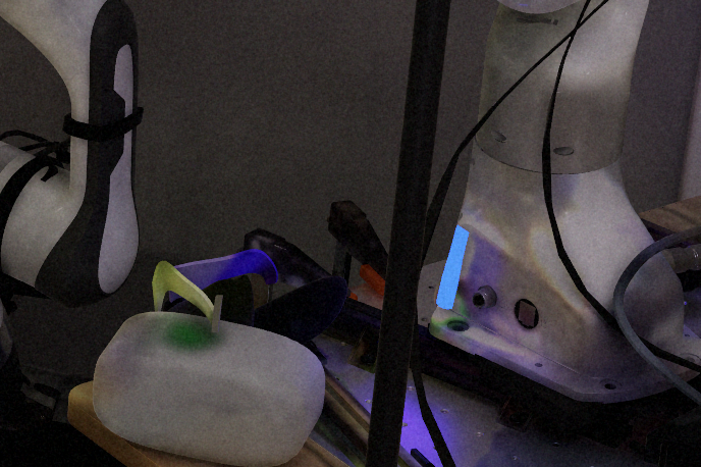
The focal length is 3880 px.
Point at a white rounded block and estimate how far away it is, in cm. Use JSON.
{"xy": [144, 394], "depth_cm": 281.2}
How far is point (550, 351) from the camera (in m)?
2.899
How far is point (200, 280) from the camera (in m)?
2.876
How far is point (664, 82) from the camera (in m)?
3.488
